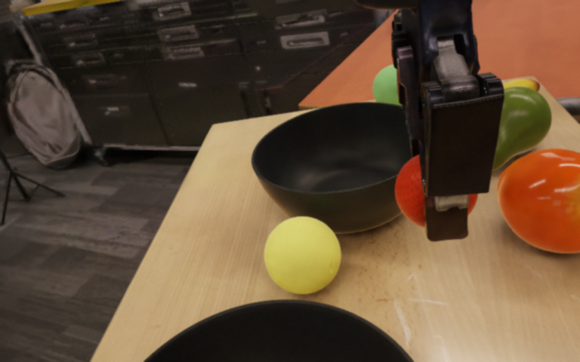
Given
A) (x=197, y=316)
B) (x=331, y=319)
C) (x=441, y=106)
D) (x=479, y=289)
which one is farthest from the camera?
(x=197, y=316)

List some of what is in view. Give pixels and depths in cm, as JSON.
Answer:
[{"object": "yellow ball", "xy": [294, 261], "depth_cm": 34.1}]

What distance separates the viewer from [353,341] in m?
0.269

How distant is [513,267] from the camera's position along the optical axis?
0.355 meters

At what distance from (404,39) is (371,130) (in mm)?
272

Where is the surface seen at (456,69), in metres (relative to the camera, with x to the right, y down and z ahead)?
(0.065, -0.044, 0.185)

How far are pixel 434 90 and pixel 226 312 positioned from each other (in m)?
0.182

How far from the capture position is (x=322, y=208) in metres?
0.384

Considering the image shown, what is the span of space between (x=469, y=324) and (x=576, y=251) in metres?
0.093

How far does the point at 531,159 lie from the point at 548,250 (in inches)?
2.62

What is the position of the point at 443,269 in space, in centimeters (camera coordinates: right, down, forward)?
(12.0, 6.9, 36.7)

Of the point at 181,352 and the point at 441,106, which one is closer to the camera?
the point at 441,106

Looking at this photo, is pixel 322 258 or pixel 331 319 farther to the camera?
pixel 322 258

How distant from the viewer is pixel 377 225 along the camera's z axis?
409 millimetres

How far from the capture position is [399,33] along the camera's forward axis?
23.9 cm

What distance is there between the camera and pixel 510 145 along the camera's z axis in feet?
1.466

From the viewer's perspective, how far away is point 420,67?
0.668 feet

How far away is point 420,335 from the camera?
0.321 metres
